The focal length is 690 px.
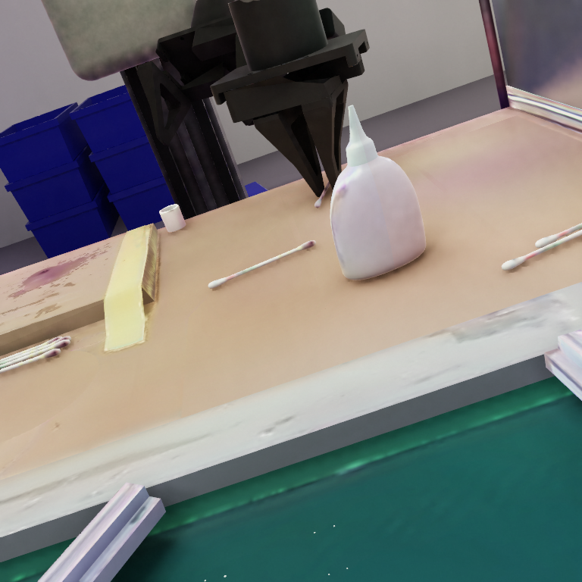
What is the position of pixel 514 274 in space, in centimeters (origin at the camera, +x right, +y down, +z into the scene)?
(10.4, -0.8, 31.8)

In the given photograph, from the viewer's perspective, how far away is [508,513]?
8.33 inches

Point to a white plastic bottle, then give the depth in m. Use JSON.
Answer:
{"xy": [373, 217], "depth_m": 0.344}

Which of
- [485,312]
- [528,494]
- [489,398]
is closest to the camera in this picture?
[528,494]

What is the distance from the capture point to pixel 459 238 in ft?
1.220

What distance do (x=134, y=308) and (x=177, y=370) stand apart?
8.9cm

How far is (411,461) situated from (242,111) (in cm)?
29.6

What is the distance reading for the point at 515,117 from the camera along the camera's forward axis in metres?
0.534

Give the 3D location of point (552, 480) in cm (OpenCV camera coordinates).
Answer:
(8.3, 6.0, 21.8)

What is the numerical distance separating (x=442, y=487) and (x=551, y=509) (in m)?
0.036

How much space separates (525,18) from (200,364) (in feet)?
1.104

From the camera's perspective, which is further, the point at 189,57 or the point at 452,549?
the point at 189,57

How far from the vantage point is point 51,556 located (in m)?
0.263

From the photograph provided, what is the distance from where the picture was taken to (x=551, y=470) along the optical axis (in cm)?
22.2

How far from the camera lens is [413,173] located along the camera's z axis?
0.493 meters

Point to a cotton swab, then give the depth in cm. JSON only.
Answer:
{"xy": [514, 261], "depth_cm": 32.1}

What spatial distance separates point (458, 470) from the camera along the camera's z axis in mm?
235

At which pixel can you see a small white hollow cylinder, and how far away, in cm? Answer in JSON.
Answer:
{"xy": [173, 217], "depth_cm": 54.7}

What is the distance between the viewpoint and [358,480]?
24.6 cm

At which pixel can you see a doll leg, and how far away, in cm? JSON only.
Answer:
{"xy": [81, 558], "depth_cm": 21.9}

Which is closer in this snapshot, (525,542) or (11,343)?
(525,542)
